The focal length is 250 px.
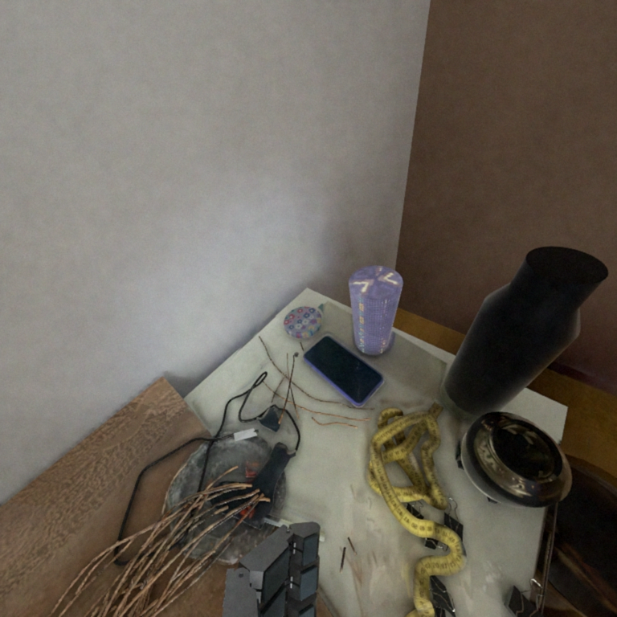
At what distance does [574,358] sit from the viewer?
102.1cm

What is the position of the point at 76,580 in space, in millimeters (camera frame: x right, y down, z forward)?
(-319, 374, 343)

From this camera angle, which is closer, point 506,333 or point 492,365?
point 506,333

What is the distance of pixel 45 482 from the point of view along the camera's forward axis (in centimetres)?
39.3

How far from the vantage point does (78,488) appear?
40.8 centimetres

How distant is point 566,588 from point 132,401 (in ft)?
3.610

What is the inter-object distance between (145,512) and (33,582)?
0.502 ft

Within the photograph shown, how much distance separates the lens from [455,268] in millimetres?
1111

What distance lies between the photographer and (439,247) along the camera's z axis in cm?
109.9

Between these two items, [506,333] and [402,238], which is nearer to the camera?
[506,333]

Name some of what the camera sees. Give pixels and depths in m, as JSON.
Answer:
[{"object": "black cable", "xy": [269, 422], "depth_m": 0.439}, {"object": "round dark pot", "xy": [489, 452], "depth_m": 0.294}, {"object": "binder clip", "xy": [517, 606], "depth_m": 0.275}, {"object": "colourful round case", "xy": [305, 323], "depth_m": 0.590}, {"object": "yellow tape measure", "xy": [426, 566], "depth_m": 0.298}, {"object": "black flask", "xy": [502, 330], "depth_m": 0.273}]

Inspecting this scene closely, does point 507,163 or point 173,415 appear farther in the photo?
point 507,163

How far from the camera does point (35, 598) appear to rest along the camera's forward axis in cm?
33.7

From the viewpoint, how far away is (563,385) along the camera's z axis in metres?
1.067

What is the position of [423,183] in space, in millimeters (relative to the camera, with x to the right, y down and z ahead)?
(452, -490, 978)

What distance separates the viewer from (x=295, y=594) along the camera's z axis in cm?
23.5

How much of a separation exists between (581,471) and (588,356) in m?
0.565

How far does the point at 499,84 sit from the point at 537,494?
96.9 centimetres
